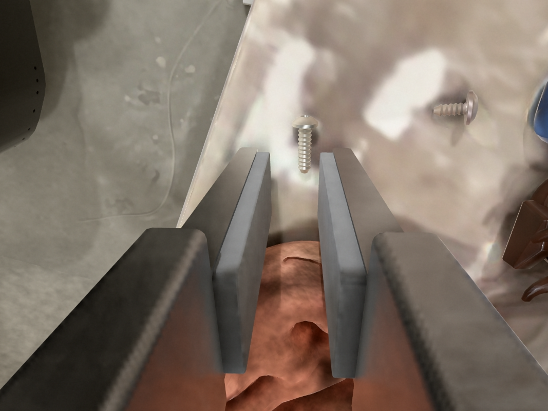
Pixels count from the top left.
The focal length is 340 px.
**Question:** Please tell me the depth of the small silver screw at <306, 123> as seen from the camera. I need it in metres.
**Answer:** I'd say 0.084 m.

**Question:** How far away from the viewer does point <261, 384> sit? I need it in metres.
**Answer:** 0.091 m, roughly.

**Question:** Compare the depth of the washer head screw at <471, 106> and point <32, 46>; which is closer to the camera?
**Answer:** The washer head screw at <471, 106> is in front.

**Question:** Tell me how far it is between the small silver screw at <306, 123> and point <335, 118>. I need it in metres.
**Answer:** They're about 0.011 m apart.

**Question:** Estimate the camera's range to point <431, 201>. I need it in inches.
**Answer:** Approximately 4.1 in.

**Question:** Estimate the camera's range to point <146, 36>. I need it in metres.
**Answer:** Estimated at 0.801 m.

